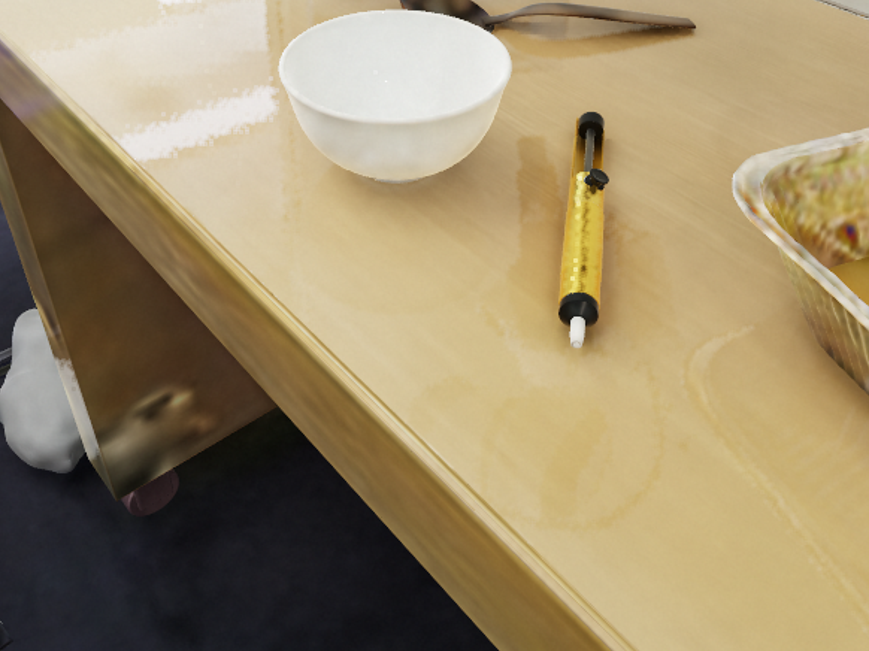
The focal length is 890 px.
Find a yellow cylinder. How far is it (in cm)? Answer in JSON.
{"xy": [577, 266], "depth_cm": 42.1}
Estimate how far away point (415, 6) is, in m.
0.640
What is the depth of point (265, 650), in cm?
108.6
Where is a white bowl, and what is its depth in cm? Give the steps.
Location: (400, 121)
Edges: (289, 97), (501, 97)
Size in pixels = 501 - 289 = 212 px
True size ≈ 10.8 cm
Distance from the camera = focal length × true size / size in pixels = 890 × 10.8 / 212 = 45.3 cm
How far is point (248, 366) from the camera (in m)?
0.490
